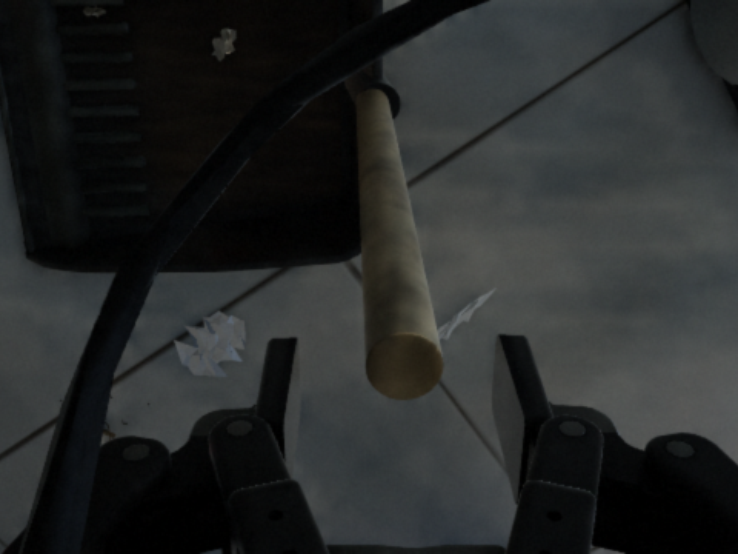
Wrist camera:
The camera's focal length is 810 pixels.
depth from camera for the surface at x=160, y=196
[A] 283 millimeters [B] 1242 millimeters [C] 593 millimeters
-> [C]
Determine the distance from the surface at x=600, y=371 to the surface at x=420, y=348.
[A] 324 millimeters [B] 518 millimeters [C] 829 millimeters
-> [B]
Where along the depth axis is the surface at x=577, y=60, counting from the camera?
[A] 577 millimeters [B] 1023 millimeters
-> [A]
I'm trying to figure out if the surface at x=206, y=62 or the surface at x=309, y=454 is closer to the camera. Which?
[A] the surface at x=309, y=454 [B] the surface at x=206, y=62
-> [B]
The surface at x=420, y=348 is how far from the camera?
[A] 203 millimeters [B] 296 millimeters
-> [A]
